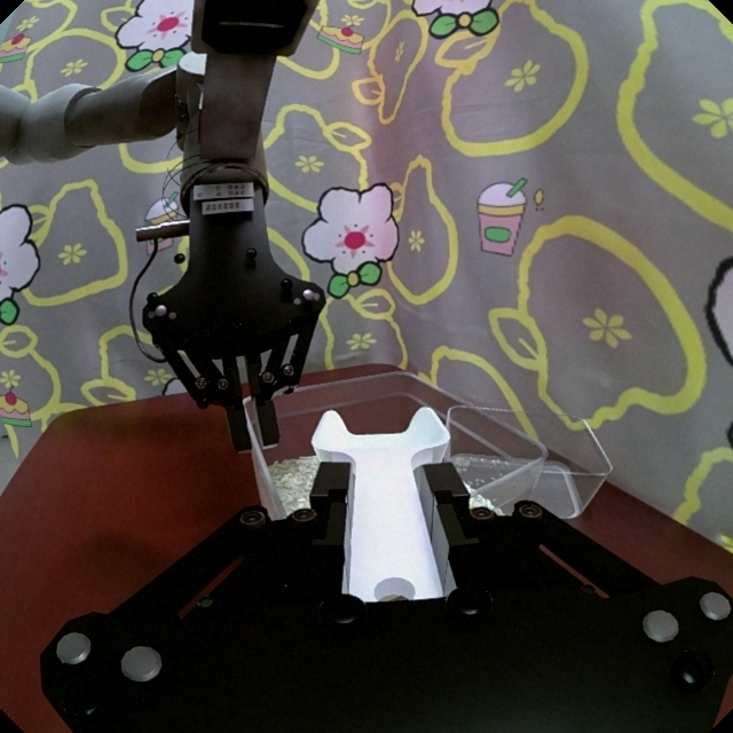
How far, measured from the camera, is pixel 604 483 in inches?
10.59

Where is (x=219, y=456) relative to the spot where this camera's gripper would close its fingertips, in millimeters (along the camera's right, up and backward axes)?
(-161, -62, -242)

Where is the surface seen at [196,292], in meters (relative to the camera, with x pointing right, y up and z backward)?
(-0.079, 0.034, -0.145)

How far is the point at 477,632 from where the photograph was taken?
0.099ft

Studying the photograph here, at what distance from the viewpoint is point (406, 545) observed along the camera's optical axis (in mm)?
69

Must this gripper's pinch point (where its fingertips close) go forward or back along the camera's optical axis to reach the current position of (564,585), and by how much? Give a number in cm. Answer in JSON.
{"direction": "back", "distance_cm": 5.2}

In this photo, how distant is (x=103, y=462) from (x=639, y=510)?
0.546 meters

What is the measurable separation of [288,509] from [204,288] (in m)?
0.111

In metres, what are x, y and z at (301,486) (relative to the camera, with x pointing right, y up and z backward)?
(-0.033, -0.061, -0.166)

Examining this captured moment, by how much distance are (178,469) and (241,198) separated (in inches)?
10.59

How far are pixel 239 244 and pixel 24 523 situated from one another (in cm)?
32.6

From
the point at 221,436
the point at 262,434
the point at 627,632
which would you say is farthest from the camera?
the point at 221,436

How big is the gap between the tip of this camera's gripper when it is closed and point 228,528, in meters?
0.047

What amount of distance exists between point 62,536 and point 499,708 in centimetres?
33.5

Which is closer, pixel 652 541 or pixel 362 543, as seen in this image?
pixel 362 543

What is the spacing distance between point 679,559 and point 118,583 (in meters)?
0.417

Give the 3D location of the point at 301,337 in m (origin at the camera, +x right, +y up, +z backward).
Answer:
(-0.031, 0.014, -0.162)

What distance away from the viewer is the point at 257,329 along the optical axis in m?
0.151

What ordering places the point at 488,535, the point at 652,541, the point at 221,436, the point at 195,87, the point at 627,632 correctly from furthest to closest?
the point at 221,436
the point at 652,541
the point at 195,87
the point at 488,535
the point at 627,632

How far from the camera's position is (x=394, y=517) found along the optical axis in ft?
0.260

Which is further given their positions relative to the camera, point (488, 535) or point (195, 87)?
point (195, 87)

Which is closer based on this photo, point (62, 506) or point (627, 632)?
point (627, 632)

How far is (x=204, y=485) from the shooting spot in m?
0.285

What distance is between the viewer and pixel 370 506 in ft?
0.275

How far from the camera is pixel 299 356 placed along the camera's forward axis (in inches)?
6.25

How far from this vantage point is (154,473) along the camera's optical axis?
29.2 cm

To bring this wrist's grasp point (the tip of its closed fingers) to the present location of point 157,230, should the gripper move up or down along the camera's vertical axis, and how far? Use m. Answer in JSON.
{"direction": "up", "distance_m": 0.105}
